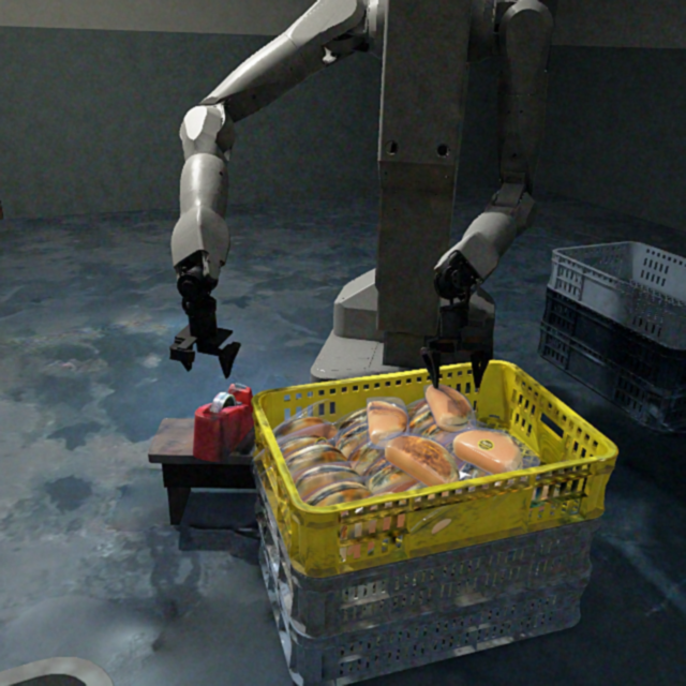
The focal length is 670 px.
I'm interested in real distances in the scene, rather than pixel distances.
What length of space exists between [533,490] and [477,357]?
1.022 ft

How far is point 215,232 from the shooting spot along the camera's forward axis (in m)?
1.377

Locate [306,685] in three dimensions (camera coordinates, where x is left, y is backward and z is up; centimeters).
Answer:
(6.7, -120.8, -62.1)

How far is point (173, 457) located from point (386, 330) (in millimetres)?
664

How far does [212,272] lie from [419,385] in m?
0.522

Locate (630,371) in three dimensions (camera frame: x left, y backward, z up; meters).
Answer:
(-0.919, -2.126, -0.091)

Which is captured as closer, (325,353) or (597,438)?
(597,438)

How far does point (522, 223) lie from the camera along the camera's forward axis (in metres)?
1.611

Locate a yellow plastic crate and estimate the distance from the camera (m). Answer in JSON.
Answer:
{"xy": [323, 556], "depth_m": 1.097}

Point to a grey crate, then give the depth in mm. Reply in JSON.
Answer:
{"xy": [599, 295], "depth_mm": 2227}

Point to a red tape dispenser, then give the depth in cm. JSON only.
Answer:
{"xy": [221, 433], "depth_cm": 147.0}

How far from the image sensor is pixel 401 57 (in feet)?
4.881

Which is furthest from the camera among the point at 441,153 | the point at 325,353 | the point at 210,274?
the point at 325,353

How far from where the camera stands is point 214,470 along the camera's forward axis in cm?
153.1

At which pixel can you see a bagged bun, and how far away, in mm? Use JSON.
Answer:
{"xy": [441, 463], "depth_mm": 1196}

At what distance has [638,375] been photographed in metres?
2.099

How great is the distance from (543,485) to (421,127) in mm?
851

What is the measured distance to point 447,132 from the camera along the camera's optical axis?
1.532 metres

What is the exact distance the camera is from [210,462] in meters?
1.520

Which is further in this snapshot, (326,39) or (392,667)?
(326,39)

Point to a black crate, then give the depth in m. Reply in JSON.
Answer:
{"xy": [661, 401], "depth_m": 2.059}

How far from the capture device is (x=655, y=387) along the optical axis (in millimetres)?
2042
